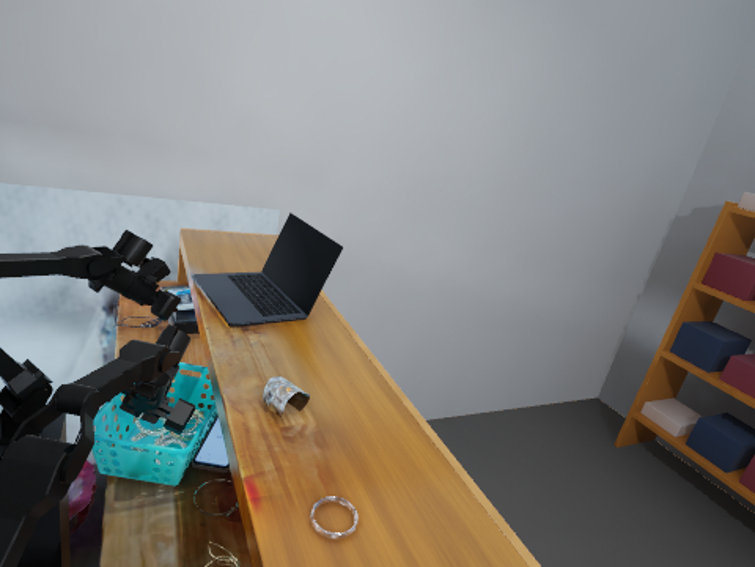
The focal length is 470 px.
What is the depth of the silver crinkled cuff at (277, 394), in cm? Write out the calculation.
True span ≈ 8.3 cm
Opposite edges: (264, 386), (300, 409)
Span in pixels = √((300 - 264)² + (409 - 386)²) = 43 px
Distance = focal length · true span / span in pixels = 470 · 8.3 / 43 = 90.7 cm
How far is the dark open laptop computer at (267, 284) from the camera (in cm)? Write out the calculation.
True span ≈ 34.9 cm
Opposite edges: (222, 314), (334, 242)
Span in pixels = √((334 - 222)² + (314 - 242)²) = 133 px
Distance = focal length · true span / span in pixels = 470 · 34.9 / 133 = 123.3 cm
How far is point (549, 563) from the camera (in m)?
2.14
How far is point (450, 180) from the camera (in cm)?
233.7
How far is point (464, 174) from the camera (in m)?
2.36
